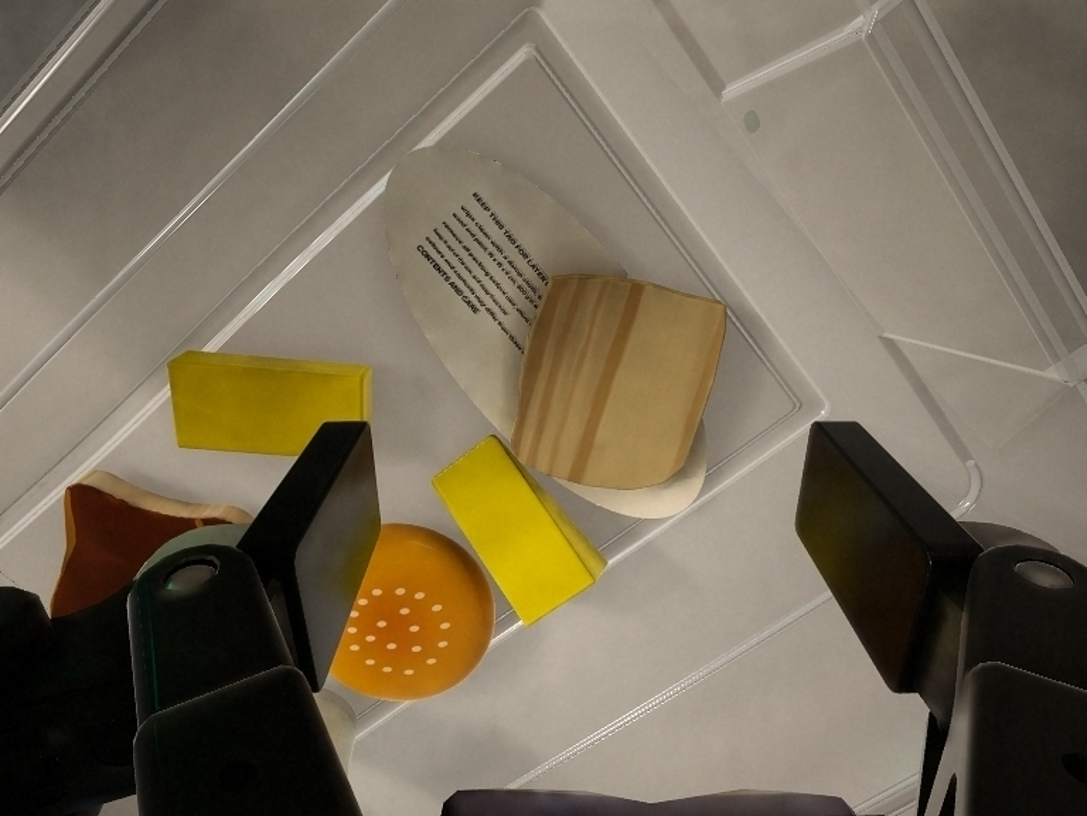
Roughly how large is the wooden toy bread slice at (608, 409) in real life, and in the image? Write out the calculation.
Physical size ≈ 6.9 cm
Opposite edges: (590, 485), (639, 280)
Size in pixels = √((639 − 590)² + (485 − 280)²) = 211 px
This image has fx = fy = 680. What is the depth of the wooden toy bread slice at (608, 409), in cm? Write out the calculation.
Depth = focal length × physical size / size in pixels = 680 × 6.9 / 211 = 22.2 cm
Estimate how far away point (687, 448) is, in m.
0.22
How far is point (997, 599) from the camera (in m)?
0.07
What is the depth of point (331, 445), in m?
0.10
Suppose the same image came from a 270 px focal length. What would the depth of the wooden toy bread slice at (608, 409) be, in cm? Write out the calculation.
Depth = focal length × physical size / size in pixels = 270 × 6.9 / 211 = 8.8 cm
